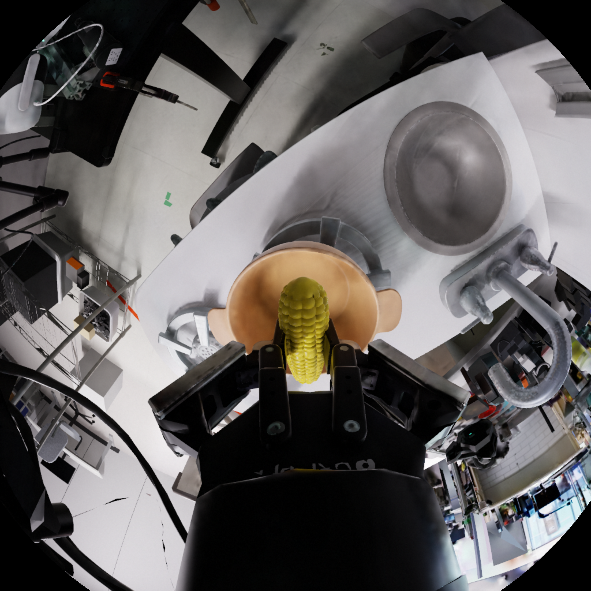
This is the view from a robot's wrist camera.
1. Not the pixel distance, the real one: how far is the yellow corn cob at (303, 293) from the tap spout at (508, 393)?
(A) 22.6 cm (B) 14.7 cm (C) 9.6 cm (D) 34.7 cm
(A) 22.6 cm
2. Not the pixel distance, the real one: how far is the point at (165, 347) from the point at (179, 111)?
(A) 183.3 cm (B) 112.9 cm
(B) 112.9 cm
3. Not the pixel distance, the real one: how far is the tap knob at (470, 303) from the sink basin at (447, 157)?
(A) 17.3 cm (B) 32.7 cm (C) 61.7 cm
(A) 17.3 cm
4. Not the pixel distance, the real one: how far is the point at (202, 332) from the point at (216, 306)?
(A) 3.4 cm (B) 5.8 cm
(A) 3.4 cm
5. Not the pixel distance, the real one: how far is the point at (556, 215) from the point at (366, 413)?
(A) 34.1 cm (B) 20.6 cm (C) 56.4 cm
(A) 34.1 cm
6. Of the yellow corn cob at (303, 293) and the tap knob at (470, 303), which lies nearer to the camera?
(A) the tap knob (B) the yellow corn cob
(B) the yellow corn cob
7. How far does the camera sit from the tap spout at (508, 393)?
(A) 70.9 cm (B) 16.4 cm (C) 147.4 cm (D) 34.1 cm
(B) 16.4 cm
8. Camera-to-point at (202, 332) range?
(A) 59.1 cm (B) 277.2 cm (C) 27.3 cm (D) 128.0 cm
(C) 27.3 cm
